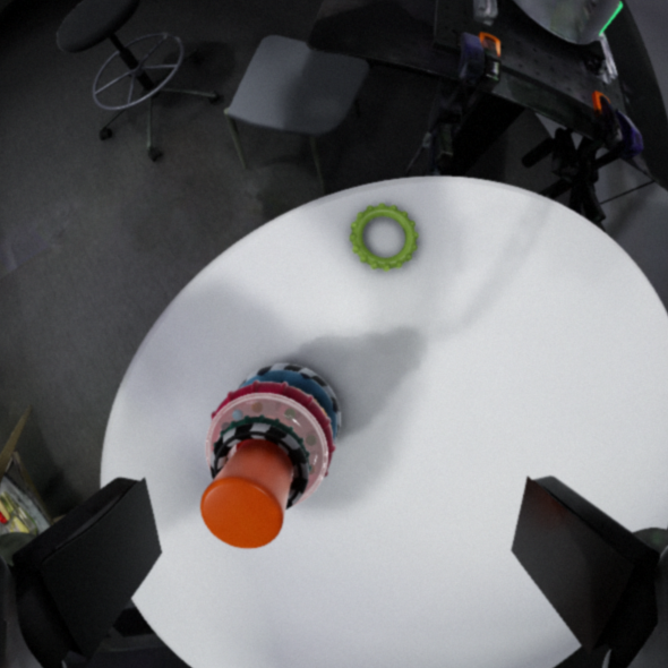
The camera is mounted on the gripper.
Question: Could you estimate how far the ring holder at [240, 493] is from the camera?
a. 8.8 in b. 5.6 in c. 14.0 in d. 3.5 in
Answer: b

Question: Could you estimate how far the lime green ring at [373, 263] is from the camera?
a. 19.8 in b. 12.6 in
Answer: b

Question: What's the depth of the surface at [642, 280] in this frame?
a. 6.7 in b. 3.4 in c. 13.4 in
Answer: c

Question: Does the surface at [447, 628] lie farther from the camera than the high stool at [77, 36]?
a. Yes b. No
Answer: b

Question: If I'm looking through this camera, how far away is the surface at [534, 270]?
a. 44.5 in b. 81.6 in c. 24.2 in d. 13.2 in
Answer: d

